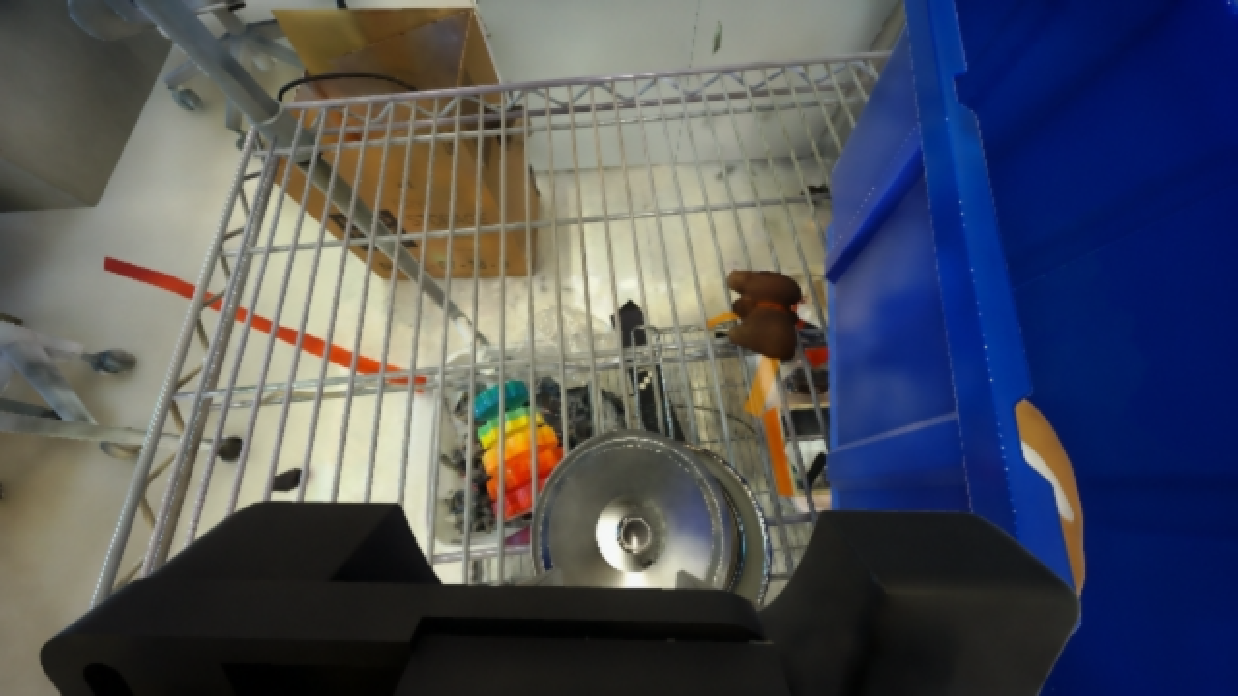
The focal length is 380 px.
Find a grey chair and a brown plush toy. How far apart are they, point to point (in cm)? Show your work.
Grey chair: pixel (49, 426), depth ≈ 68.5 cm
Brown plush toy: pixel (778, 298), depth ≈ 24.6 cm
Gap across the image ≈ 113.3 cm
Depth gap = 68.5 − 24.6 = 43.9 cm
Distance = √(gap across the image² + depth gap²) = √(113.3² + 43.9²) = 121.5 cm
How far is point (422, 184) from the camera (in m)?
0.781
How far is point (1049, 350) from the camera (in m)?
0.208
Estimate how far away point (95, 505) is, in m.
0.901
